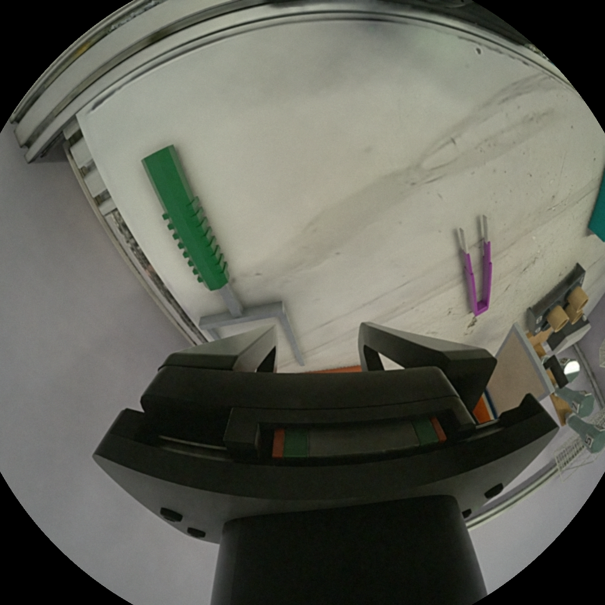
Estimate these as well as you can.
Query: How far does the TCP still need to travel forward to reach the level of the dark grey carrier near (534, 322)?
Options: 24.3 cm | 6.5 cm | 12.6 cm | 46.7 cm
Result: 12.6 cm
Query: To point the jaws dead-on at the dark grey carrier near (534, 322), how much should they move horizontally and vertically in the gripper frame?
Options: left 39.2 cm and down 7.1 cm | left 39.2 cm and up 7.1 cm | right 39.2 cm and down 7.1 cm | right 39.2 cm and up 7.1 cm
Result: right 39.2 cm and down 7.1 cm
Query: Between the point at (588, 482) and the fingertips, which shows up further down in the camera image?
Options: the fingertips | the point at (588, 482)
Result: the point at (588, 482)
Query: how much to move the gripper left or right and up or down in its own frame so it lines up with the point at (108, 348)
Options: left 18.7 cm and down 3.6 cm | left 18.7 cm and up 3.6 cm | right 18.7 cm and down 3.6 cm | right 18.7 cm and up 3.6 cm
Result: left 18.7 cm and down 3.6 cm
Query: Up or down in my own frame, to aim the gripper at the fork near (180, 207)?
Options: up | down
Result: up
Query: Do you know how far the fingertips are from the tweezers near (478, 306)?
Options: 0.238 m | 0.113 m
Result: 0.238 m
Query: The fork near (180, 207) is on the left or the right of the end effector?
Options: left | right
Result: left
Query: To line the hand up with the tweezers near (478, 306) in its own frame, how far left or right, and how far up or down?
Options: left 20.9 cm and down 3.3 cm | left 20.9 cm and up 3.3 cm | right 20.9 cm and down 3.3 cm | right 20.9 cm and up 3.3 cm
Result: right 20.9 cm and down 3.3 cm
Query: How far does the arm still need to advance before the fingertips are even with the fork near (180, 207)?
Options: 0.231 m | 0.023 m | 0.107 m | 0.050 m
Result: 0.023 m
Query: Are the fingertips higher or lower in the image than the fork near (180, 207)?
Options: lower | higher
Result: lower
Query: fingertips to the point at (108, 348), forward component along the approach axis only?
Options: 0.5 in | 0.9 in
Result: 0.9 in
